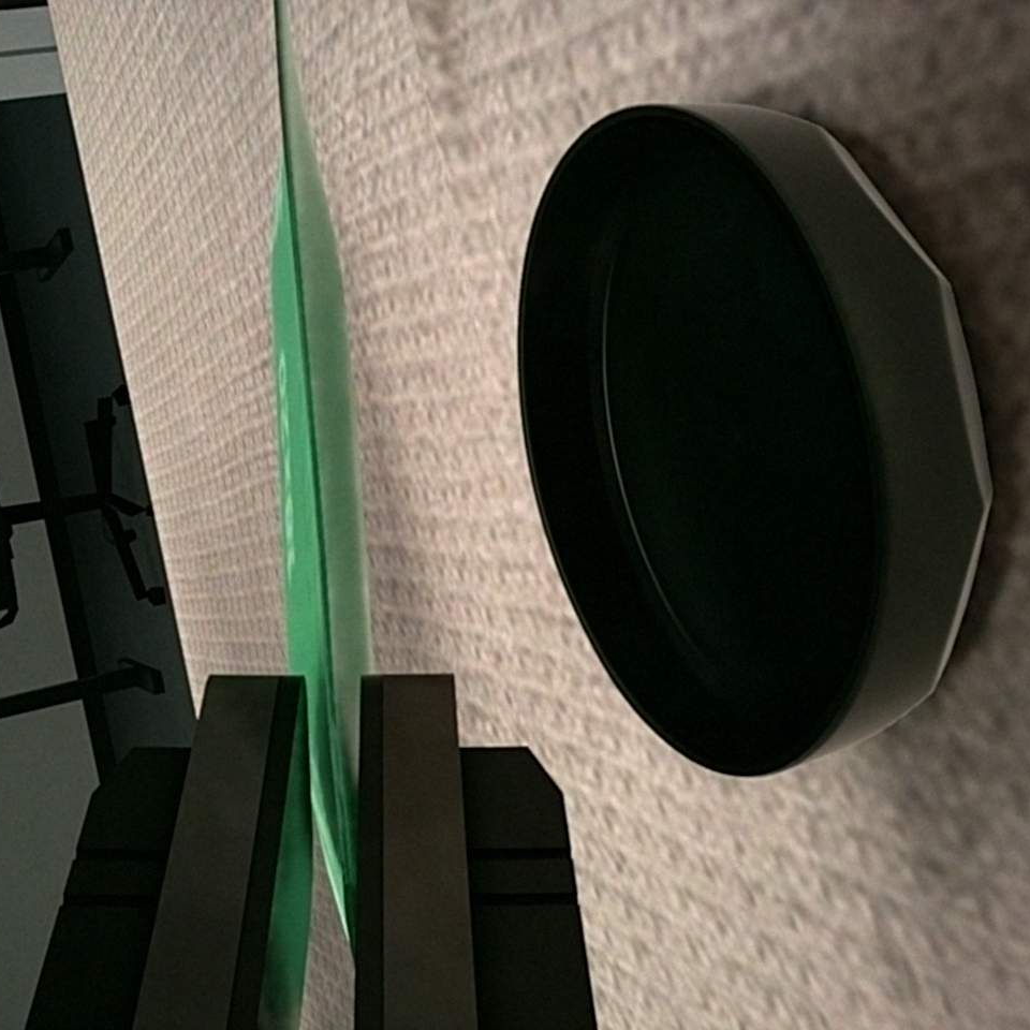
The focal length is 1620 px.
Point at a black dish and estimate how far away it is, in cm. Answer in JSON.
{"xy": [675, 411], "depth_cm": 21.6}
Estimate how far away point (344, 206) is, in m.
0.349
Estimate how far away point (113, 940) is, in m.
0.097
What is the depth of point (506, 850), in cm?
10.4
